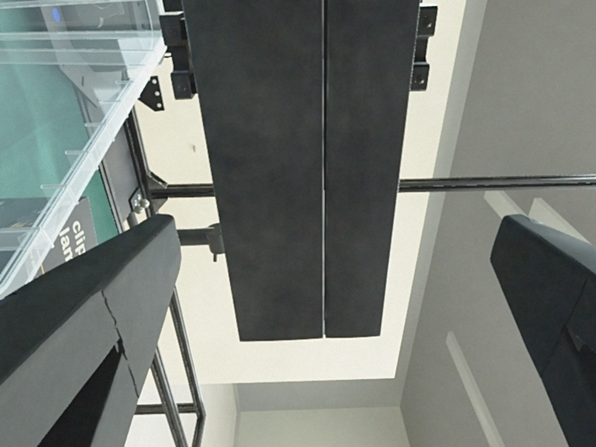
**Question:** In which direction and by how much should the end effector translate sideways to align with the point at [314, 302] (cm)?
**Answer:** Left by 0.3 cm

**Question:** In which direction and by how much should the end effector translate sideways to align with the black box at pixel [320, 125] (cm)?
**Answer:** Left by 0.3 cm

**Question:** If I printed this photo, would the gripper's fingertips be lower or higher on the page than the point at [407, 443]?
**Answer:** Higher

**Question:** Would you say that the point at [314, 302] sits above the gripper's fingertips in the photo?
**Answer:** No

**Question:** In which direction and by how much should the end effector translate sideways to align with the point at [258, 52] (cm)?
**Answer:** Left by 1.7 cm

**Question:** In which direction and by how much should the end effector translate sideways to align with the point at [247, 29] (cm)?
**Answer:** Left by 1.9 cm

